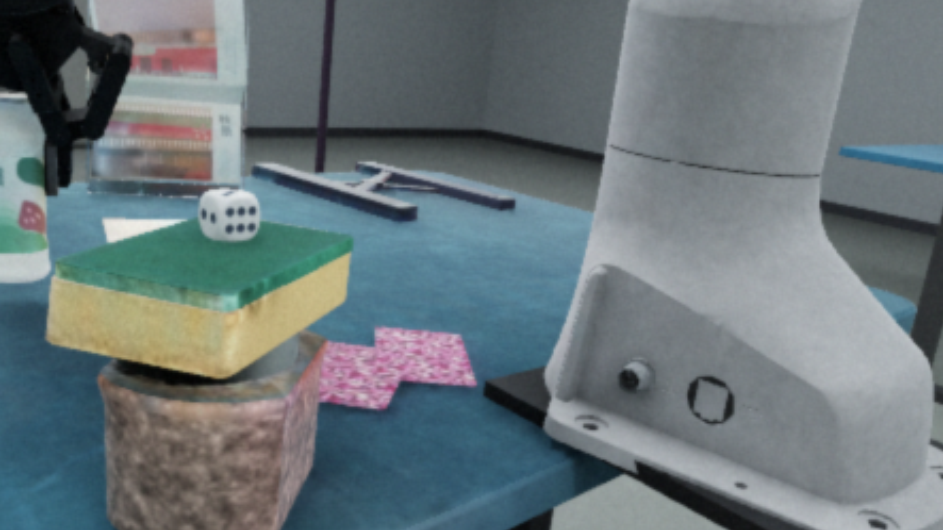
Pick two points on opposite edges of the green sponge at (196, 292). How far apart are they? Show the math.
Real span ~ 9.9 cm
Endpoints: (55, 272), (329, 311)
Apparent span = sqrt((329 - 55)**2 + (311 - 272)**2) = 277 px
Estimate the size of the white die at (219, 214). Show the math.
Real span ~ 2.4 cm
Endpoints: (197, 214), (259, 214)
Apparent span = 259 - 197 = 62 px
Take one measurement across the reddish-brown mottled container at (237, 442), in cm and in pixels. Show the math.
Real span ~ 8.1 cm
Endpoints: (106, 451), (314, 437)
Apparent span = sqrt((314 - 106)**2 + (451 - 437)**2) = 208 px
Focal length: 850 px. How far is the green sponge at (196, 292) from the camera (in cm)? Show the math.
Depth = focal length * real span / apparent span = 850 * 9.9 / 277 = 30.4 cm
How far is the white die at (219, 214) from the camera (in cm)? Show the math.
Depth = focal length * real span / apparent span = 850 * 2.4 / 62 = 32.9 cm
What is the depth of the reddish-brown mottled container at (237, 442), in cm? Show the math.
Depth = focal length * real span / apparent span = 850 * 8.1 / 208 = 33.1 cm
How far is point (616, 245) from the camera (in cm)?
42.7
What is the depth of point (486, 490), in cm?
38.0
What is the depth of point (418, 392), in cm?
47.3
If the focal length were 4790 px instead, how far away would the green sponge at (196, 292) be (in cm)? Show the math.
Depth = focal length * real span / apparent span = 4790 * 9.9 / 277 = 171.2 cm
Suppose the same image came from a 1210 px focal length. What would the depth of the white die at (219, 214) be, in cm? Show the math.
Depth = focal length * real span / apparent span = 1210 * 2.4 / 62 = 46.8 cm
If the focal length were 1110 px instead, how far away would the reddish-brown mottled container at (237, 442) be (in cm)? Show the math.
Depth = focal length * real span / apparent span = 1110 * 8.1 / 208 = 43.2 cm
